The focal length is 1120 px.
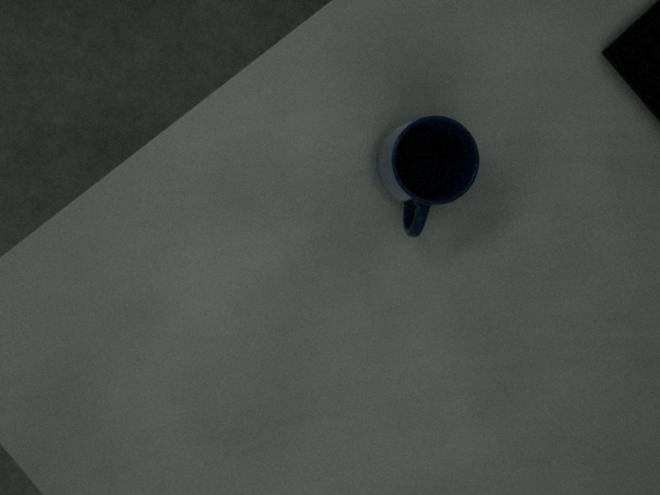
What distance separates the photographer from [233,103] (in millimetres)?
1074

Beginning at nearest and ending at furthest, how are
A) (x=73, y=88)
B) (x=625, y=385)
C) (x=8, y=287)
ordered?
(x=8, y=287)
(x=625, y=385)
(x=73, y=88)

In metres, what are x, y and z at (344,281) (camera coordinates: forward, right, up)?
(1.094, 0.014, -0.033)

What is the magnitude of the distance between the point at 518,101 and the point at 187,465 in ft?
1.581

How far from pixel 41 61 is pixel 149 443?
0.873 meters

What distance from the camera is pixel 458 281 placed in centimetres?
110.8

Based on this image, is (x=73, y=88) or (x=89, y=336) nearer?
(x=89, y=336)

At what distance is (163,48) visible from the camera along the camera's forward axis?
5.814 feet

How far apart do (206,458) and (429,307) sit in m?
0.263

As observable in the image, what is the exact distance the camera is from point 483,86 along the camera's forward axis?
1.103m

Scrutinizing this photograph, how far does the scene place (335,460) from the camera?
1100 mm

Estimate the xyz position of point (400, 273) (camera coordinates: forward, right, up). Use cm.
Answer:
(110.0, 7.0, -2.6)

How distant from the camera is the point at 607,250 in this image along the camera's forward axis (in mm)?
1125

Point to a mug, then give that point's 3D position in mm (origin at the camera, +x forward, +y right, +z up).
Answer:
(435, 157), at (1093, 104, 88)

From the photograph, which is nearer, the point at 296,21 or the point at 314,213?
the point at 314,213

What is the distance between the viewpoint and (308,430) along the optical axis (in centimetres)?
109.5

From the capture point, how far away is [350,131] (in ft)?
3.572

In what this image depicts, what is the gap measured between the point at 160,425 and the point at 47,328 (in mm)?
142
